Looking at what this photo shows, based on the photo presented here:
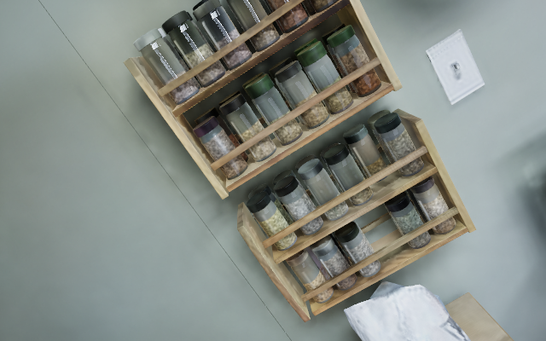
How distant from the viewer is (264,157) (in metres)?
0.634

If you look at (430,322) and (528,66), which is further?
(528,66)

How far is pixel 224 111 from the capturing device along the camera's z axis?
0.612 metres

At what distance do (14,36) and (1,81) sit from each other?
7.5cm

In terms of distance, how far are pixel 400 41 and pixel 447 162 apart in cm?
24.4

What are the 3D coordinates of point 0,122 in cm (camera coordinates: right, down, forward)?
(-44.2, -7.8, 66.7)

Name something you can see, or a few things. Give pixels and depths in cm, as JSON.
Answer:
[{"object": "spice rack jar", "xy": [310, 274], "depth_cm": 70.6}]

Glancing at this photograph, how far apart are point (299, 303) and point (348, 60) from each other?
1.396 ft

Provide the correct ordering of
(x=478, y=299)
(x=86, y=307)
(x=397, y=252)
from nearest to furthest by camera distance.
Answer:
(x=397, y=252) < (x=86, y=307) < (x=478, y=299)

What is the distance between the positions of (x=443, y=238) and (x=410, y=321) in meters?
0.149

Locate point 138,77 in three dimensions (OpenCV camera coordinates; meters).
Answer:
(-0.186, -0.129, 0.569)

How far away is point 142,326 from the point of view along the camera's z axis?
0.807m

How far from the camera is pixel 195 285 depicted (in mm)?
793

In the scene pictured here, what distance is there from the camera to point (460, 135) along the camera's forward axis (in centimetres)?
76.0

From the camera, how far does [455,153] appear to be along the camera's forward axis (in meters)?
0.770

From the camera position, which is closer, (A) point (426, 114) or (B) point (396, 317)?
(B) point (396, 317)

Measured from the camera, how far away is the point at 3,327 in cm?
77.6

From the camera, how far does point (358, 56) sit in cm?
59.5
